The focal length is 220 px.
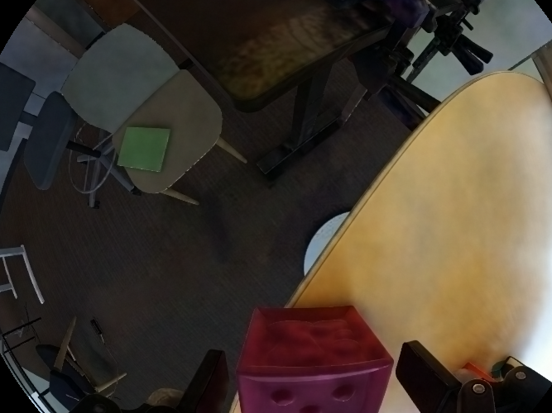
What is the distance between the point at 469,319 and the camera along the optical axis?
105 millimetres

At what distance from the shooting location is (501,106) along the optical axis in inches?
4.24

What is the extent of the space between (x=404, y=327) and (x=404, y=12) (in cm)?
25.2

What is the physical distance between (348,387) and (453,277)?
105 mm

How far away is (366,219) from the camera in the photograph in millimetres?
112

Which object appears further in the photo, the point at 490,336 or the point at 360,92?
the point at 360,92

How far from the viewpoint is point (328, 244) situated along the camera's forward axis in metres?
0.11

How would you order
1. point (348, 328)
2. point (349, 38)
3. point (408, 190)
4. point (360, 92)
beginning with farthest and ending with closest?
point (360, 92) > point (349, 38) > point (408, 190) > point (348, 328)

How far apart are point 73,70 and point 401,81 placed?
92.8 cm

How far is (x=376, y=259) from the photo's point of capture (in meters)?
0.11

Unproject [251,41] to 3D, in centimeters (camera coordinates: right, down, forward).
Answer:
(-2.2, -13.7, 14.8)

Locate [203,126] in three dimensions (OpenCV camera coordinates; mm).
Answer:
(-276, -298, 768)

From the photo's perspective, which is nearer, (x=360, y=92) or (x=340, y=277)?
(x=340, y=277)

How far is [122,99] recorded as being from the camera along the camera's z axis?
692mm

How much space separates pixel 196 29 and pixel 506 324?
1.308ft

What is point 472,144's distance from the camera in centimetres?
10.9

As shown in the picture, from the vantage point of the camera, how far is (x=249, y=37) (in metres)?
0.15
